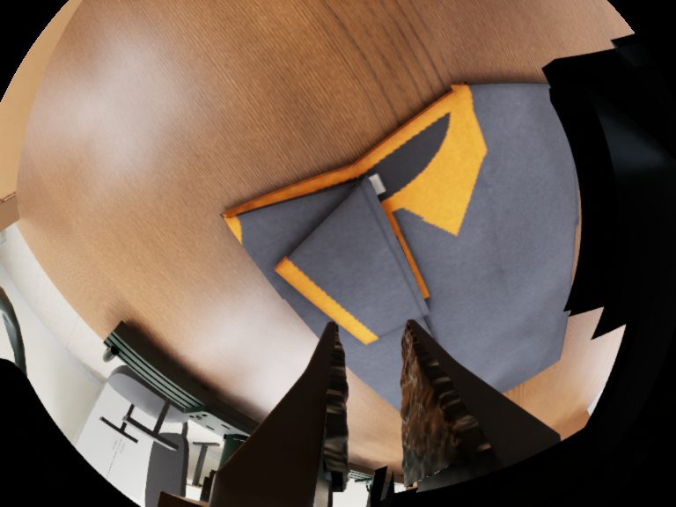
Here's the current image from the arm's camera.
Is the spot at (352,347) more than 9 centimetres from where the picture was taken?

Yes

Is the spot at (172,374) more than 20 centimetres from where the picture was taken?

Yes

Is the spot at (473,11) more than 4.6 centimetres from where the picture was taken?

Yes

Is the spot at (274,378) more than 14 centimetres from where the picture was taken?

Yes

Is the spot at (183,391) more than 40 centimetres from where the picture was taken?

No

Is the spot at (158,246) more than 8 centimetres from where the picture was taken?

Yes

